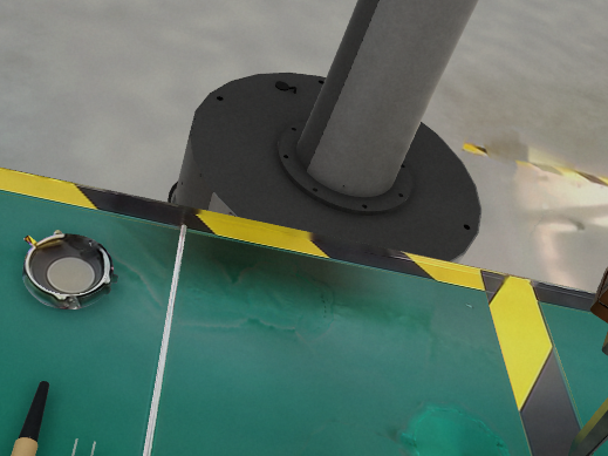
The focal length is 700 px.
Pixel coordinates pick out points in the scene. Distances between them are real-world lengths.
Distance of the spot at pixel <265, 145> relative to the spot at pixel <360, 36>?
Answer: Roughly 282 millimetres.
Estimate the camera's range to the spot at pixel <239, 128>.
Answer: Approximately 1241 millimetres.
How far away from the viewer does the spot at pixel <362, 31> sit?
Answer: Depth: 1026 millimetres.
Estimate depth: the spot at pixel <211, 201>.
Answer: Close to 1111 millimetres.
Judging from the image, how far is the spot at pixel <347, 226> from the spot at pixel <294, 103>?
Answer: About 328 millimetres.
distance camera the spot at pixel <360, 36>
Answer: I'd say 1032 millimetres.
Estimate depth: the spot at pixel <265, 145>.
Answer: Estimated at 1226 millimetres.
